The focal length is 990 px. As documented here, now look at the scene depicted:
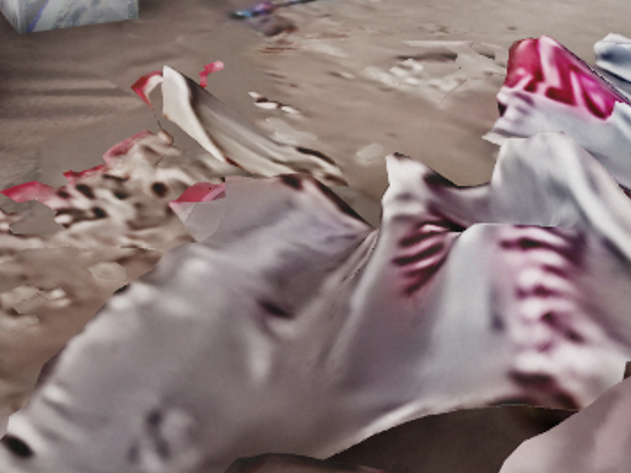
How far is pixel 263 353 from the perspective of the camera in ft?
0.798

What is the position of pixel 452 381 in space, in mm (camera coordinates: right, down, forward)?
(29, 31, 207)

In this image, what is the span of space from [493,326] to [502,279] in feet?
0.034

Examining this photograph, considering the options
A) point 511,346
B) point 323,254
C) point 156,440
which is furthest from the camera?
point 323,254

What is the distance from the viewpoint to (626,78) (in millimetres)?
388

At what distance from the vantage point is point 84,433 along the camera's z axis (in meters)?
0.223

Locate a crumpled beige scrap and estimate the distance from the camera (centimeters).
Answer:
(210, 116), 33.2 centimeters

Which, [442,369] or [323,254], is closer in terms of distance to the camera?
[442,369]

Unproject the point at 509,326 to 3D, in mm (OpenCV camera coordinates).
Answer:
(40, 19, 205)

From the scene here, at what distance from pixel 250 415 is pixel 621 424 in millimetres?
88

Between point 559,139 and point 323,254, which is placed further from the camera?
point 323,254

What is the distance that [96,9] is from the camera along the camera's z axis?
0.416 m

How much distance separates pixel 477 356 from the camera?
20.6 cm

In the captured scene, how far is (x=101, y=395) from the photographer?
0.227 m

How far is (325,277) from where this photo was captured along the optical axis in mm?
259

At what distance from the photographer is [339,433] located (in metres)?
0.214

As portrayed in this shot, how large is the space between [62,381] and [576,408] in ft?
0.371

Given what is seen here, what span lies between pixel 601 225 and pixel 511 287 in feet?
0.087
